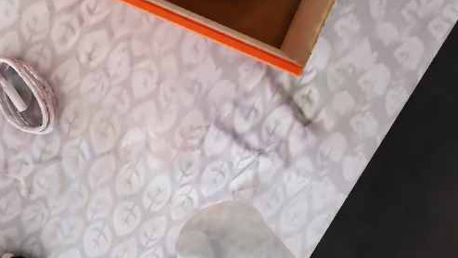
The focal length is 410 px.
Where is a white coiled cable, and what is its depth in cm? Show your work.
Pixel: (27, 73)
Endpoints: (0, 56), (45, 133)
Apparent size = √((45 − 0)² + (133 − 56)²) = 89 px
True size ≈ 6.0 cm
Distance from the camera = focal length × true size ÷ apparent size = 410 × 6.0 ÷ 89 = 27.6 cm
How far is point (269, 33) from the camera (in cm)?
28.6
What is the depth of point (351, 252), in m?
0.434
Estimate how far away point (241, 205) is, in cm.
12.5
